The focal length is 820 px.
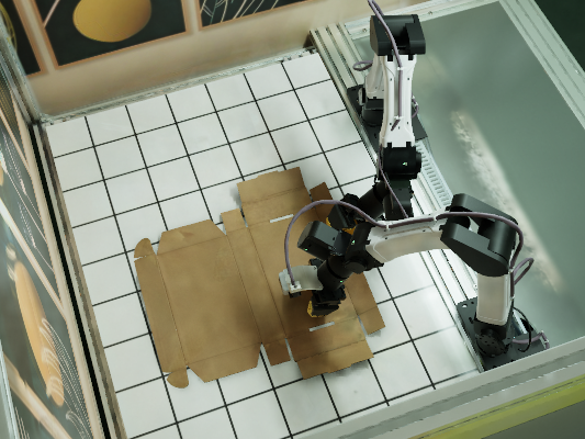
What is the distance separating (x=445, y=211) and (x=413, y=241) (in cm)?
8.1

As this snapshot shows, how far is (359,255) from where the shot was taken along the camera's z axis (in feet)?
4.875

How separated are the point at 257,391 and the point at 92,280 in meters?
0.431

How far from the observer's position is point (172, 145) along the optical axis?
75.86 inches

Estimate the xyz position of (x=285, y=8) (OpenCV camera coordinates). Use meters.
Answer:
(-0.016, -0.520, 2.017)

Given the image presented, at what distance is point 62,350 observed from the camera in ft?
4.631

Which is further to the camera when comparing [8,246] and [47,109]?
[47,109]

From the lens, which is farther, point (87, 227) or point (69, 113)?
point (69, 113)

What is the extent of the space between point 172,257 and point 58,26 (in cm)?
57.1

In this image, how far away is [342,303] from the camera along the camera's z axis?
1722 millimetres

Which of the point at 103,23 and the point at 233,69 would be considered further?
the point at 233,69

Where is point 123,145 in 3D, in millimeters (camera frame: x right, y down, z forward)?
(-397, -174, 1926)

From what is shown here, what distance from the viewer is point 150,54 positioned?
6.514 feet

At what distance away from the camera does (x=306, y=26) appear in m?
2.100

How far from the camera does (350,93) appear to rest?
78.25 inches

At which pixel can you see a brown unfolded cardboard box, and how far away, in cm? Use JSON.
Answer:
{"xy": [227, 325], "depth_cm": 169.5}

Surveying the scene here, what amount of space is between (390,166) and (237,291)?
1.375 feet

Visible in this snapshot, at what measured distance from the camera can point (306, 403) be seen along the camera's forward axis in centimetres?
161.5
